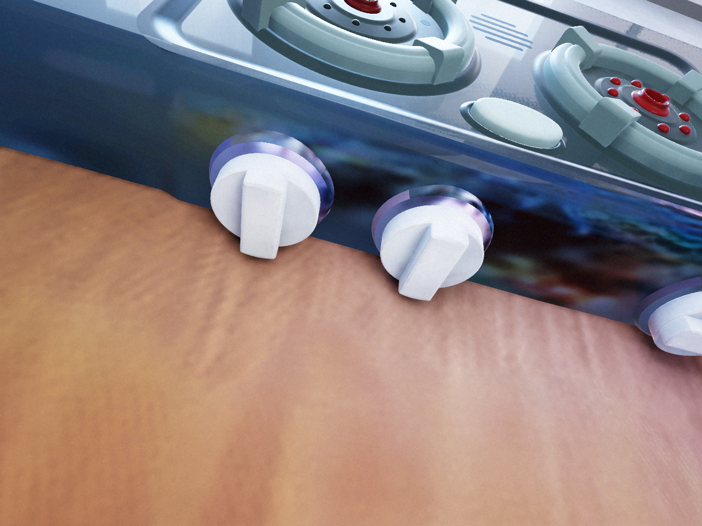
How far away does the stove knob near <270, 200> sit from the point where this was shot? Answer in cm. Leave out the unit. 10.3
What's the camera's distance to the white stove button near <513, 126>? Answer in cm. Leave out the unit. 12.1
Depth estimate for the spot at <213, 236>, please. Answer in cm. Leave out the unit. 12.6
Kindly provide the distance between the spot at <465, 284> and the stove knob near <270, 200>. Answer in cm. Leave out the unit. 7.2
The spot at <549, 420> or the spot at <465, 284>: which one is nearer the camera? spot at <549, 420>
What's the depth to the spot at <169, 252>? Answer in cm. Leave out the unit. 11.9
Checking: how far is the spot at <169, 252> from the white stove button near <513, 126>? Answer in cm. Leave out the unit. 10.4
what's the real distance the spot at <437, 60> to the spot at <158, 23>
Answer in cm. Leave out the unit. 7.7
